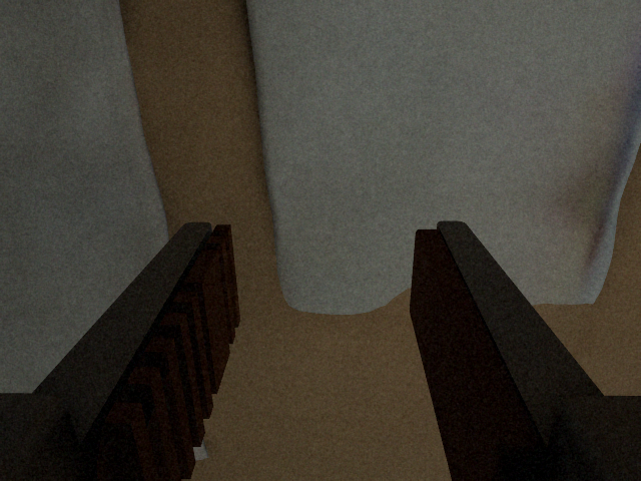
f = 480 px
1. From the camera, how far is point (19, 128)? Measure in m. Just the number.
0.172
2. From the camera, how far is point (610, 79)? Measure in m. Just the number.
0.149
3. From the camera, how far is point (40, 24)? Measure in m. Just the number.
0.157
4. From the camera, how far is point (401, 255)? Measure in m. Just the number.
0.188
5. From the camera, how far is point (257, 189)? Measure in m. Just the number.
0.181
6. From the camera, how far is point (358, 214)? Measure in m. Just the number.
0.178
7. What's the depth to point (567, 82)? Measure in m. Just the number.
0.150
